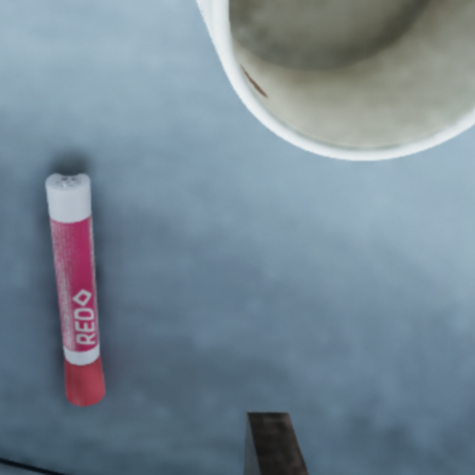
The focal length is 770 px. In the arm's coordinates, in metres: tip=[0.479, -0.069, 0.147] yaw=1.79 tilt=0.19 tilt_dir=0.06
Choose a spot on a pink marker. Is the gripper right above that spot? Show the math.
Pink marker: pixel (73, 239)
Spot straight below the gripper: (132, 104)
Gap right in the picture ≈ -0.025 m
Gap up in the picture ≈ -0.056 m
Picture right, in the arm's axes = (cos(yaw), sin(yaw)) = (cos(1.79), sin(1.79)) = (-0.217, 0.976)
Picture up, in the arm's axes = (-sin(yaw), cos(yaw)) = (-0.976, -0.217)
Move = gap right × picture right + gap up × picture up = -0.025 × (-0.217, 0.976) + (-0.056) × (-0.976, -0.217) = (0.060, -0.012) m
New position = tip + move = (0.479, -0.069) + (0.060, -0.012) = (0.539, -0.081) m
Length of the move = √(0.060² + (-0.012)²) = 0.061 m
Lined up (within 0.02 m)? 0.061 ≥ 0.02, so no
